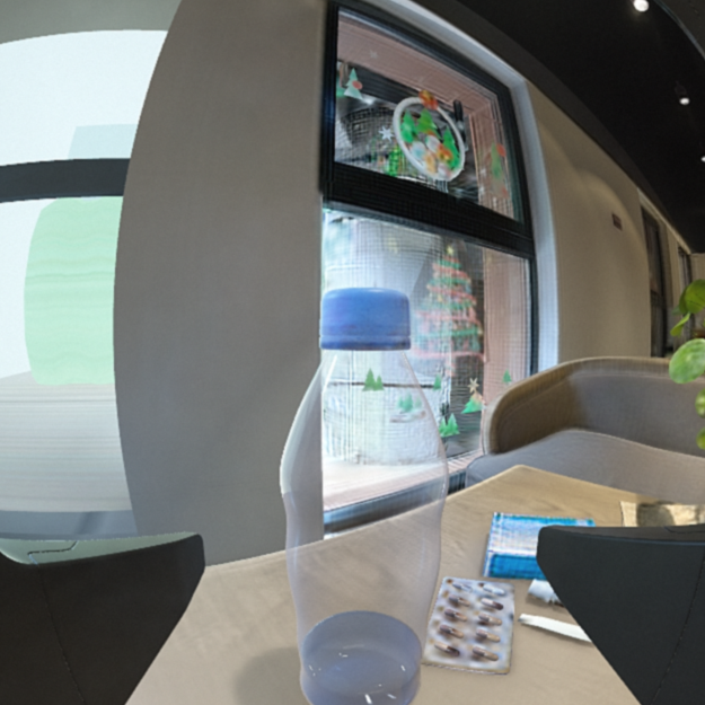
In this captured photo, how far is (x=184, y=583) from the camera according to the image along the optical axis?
0.201 feet

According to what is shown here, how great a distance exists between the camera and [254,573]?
250 mm

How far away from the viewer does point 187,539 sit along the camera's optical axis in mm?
67

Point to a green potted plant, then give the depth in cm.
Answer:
(695, 353), 19.1 cm

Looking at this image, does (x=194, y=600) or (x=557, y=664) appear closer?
(x=557, y=664)

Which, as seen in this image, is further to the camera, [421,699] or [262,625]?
[262,625]

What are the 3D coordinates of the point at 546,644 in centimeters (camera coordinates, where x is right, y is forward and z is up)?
(12.9, 15.2, -19.3)

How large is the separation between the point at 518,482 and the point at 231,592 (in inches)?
15.24

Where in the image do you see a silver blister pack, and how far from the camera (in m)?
(485, 610), 0.197 m

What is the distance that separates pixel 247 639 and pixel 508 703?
0.168 m

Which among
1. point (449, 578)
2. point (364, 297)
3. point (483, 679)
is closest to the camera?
point (364, 297)

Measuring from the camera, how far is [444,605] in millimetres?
210

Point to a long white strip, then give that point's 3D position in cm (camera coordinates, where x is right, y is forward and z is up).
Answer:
(548, 623), at (13.5, 16.5, -18.5)

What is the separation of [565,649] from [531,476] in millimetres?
327

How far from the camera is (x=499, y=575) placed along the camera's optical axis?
0.236 m

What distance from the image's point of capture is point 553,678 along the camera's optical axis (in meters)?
0.121

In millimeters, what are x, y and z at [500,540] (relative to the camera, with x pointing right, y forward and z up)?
(127, 256, -161)

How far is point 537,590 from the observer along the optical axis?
196 millimetres

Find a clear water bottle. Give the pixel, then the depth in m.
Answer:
(338, 463), 0.104 m

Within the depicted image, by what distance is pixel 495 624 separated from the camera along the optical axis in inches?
7.06

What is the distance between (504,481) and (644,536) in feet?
1.482
